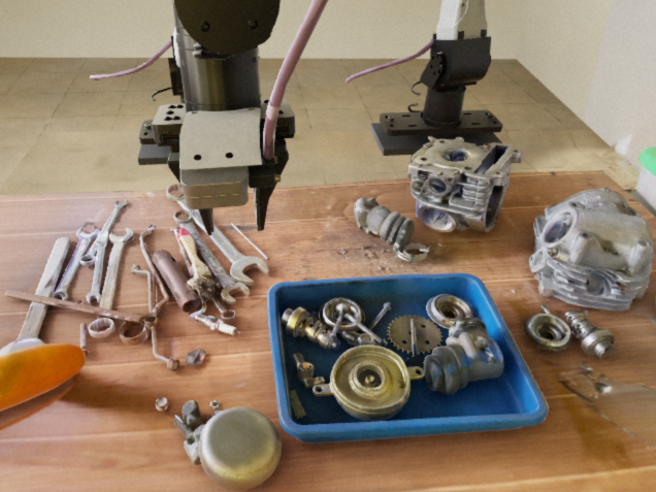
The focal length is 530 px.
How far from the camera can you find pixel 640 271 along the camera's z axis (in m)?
0.609

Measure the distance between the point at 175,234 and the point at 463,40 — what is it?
0.506 meters

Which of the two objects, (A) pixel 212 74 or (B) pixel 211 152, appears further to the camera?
(A) pixel 212 74

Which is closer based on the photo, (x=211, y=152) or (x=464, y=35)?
(x=211, y=152)

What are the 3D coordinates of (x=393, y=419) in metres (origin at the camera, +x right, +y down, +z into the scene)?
(0.059, 0.158, 0.488)

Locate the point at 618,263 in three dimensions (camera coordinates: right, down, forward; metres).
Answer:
(0.319, 0.020, 0.604)

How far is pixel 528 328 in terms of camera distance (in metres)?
0.585

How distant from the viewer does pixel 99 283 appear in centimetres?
61.2

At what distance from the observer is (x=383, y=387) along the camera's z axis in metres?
0.490

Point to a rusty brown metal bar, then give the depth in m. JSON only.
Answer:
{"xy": [88, 308], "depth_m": 0.566}

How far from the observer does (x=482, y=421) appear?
0.459 metres

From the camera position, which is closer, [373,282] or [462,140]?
[373,282]

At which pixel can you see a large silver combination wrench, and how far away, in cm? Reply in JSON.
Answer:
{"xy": [222, 243], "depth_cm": 67.4}

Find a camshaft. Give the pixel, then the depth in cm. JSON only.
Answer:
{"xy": [302, 320], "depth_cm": 55.1}

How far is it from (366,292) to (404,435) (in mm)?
175

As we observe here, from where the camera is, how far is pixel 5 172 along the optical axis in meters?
2.038

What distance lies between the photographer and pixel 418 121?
92.0 centimetres

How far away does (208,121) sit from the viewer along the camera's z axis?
1.188 ft

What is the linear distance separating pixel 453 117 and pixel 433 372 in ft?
1.727

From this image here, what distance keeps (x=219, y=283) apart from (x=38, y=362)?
204mm
